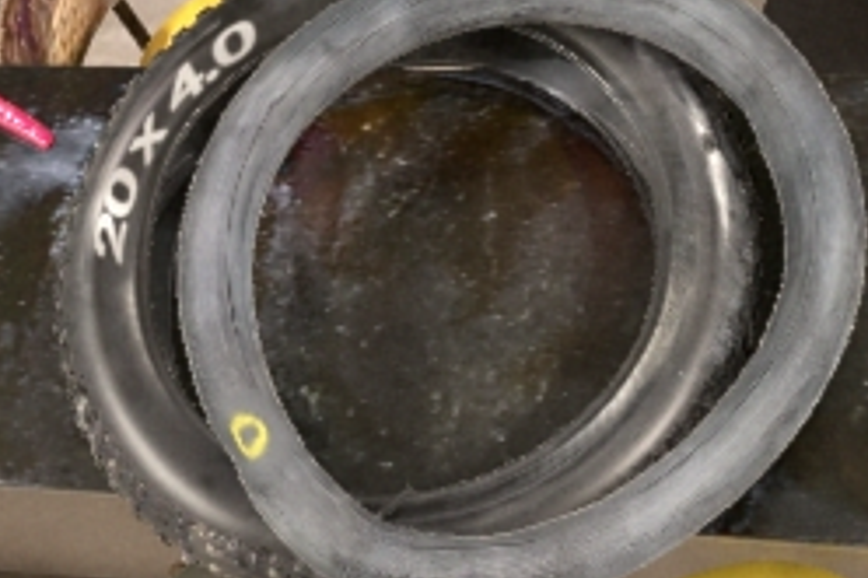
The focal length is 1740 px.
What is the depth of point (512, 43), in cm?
151.6
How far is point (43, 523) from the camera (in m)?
2.246
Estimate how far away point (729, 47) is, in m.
1.319
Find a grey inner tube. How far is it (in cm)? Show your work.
Pixel: (337, 527)
Edge pixels: (215, 433), (828, 99)
Size in pixels = sqrt((828 - 215)^2 + (433 - 99)^2) = 698 px
True size: about 52.1 cm
Depth = focal length * true size / size in pixels = 1740 * 52.1 / 698 = 129.9 cm
